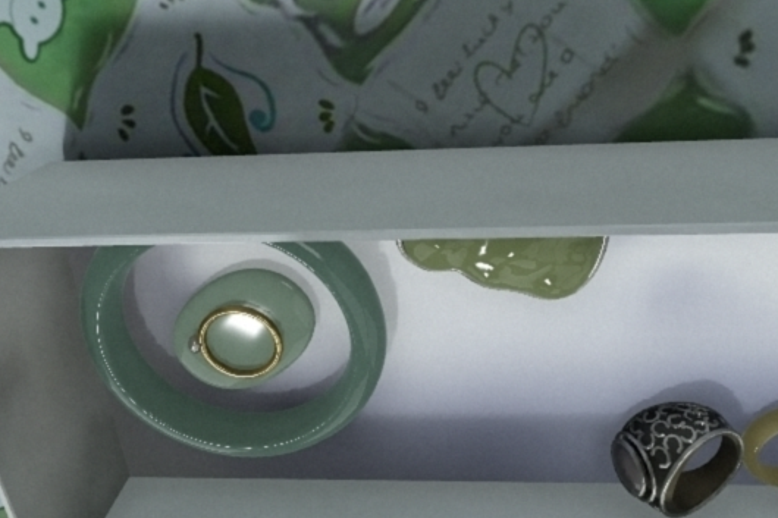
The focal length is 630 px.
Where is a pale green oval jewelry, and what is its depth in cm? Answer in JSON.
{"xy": [273, 297], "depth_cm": 14.4}
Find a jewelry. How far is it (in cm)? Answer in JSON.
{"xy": [193, 344], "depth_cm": 14.7}
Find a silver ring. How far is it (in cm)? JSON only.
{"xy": [671, 439], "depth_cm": 14.4}
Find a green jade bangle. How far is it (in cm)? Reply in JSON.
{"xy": [97, 320], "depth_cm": 14.2}
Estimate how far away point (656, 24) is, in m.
0.125
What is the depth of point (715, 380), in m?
0.149
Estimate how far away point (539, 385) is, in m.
0.154
